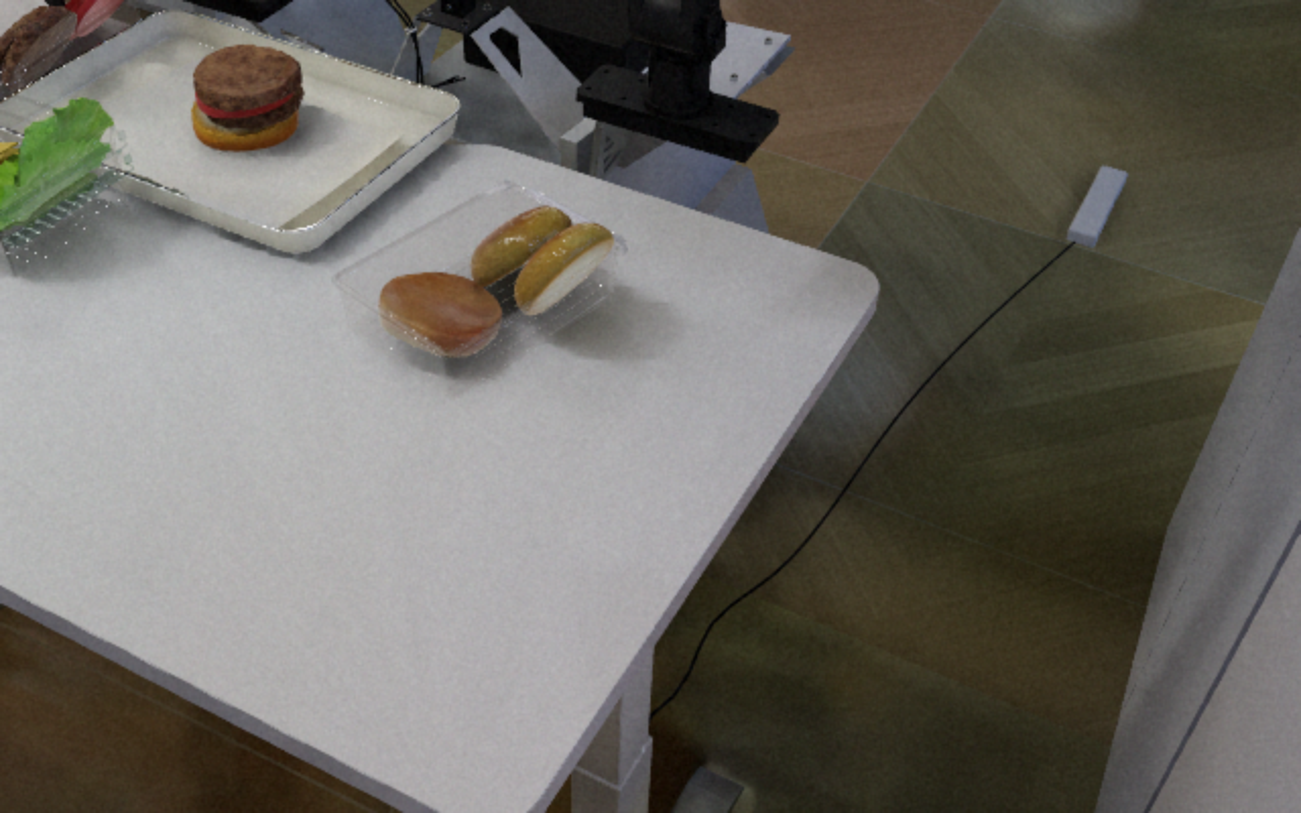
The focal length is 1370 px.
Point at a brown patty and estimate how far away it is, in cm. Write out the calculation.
Location: (35, 41)
Opposite edges: (8, 53), (70, 11)
Size in pixels = √((70 − 8)² + (53 − 11)²) = 75 px
Actual size ≈ 6.9 cm
Distance from the camera = focal length × actual size ÷ size in pixels = 1370 × 6.9 ÷ 75 = 126.0 cm
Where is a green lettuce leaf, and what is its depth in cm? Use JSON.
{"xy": [64, 127], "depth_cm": 107.9}
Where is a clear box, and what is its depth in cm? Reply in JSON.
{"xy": [49, 226], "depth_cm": 108.7}
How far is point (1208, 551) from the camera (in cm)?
147.8
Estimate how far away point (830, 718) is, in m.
1.807
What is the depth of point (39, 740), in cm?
173.7
